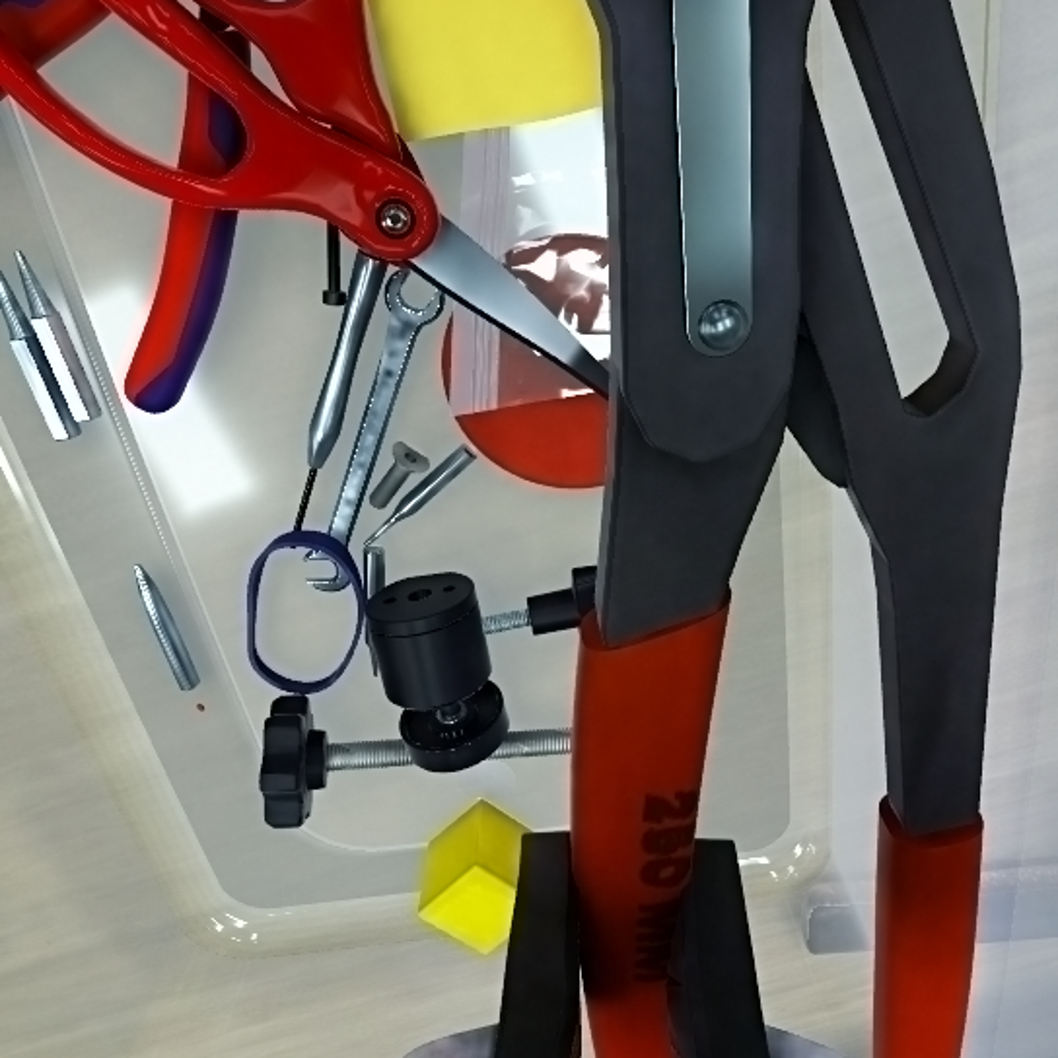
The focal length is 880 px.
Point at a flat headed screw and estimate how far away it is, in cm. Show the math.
Pixel: (411, 463)
Opposite edges: (390, 501), (414, 450)
Apparent span = sqrt((414 - 390)**2 + (501 - 450)**2) = 56 px
Physical span ~ 1.5 cm
Distance from the camera = focal length * physical span / apparent span = 880 * 1.5 / 56 = 23.6 cm
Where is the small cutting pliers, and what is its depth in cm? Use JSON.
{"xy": [156, 391], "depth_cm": 20.1}
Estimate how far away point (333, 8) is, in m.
0.166
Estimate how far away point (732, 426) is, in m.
0.077
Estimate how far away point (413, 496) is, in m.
0.225
